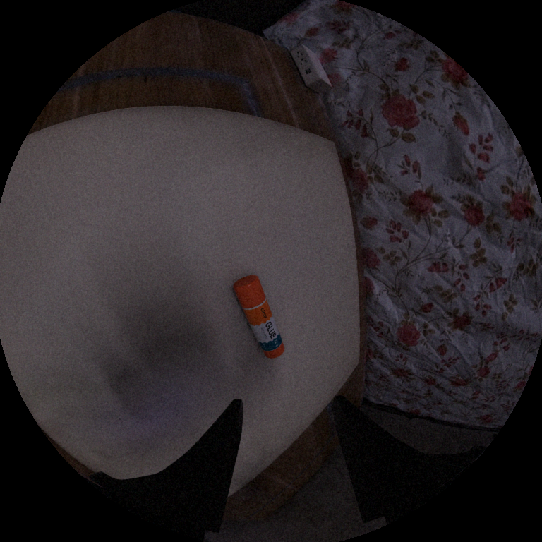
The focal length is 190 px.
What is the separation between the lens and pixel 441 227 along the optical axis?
29.0cm

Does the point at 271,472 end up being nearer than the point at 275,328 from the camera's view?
No

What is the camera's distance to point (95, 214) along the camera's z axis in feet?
0.343

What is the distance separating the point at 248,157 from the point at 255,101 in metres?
0.128

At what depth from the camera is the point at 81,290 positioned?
10.0 cm

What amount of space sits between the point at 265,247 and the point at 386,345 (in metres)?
0.584

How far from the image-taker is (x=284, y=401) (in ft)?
0.904

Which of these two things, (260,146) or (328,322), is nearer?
(260,146)

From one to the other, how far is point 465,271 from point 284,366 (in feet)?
1.472

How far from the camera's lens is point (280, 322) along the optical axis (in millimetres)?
258

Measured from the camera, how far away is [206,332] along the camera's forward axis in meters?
0.183

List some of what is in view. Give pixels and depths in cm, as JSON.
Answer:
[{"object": "white power socket box", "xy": [306, 63], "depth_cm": 26.1}, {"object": "orange glue stick", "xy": [269, 337], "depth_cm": 20.9}]

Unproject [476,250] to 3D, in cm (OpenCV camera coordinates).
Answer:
(44.7, -4.4, 24.4)

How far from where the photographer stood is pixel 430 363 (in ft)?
1.388

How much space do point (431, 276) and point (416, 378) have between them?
43.1 cm

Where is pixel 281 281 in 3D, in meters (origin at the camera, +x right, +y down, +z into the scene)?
(0.015, 0.015, 0.255)

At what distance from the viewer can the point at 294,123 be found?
280mm
